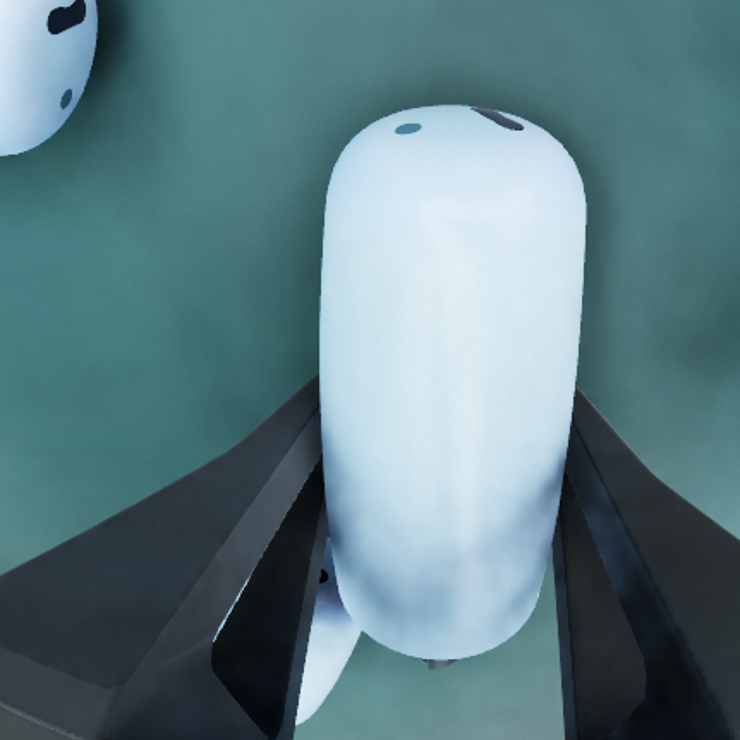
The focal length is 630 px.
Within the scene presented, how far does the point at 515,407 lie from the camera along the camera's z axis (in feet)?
0.237

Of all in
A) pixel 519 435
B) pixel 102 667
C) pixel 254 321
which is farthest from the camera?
pixel 254 321

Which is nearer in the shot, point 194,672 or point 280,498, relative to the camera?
point 194,672

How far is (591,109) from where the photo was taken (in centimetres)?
7.8

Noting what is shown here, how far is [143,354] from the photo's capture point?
127 mm

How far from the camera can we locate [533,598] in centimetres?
10.9

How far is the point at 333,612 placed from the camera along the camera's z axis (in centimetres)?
13.2

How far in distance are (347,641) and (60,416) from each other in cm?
8.7

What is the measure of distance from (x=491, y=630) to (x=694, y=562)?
0.056m

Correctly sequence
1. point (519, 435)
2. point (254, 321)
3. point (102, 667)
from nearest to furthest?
point (102, 667) < point (519, 435) < point (254, 321)

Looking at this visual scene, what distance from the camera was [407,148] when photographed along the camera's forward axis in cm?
6.2

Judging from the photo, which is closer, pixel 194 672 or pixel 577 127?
pixel 194 672

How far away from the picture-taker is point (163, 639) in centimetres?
5.1

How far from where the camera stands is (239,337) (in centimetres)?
11.9

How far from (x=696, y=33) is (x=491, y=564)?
8.1 centimetres

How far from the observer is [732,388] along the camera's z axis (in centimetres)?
11.2

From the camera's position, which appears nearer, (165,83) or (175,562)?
(175,562)

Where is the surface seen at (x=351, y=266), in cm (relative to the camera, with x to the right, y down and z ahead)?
(-0.2, -1.1, 6.7)

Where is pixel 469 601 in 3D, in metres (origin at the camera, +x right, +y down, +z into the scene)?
(0.014, 0.037, 0.096)

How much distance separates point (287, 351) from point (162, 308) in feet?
0.083

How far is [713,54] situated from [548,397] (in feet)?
0.173

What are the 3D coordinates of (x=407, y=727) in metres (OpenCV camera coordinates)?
(0.011, 0.189, 0.298)

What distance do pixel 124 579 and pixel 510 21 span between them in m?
0.080
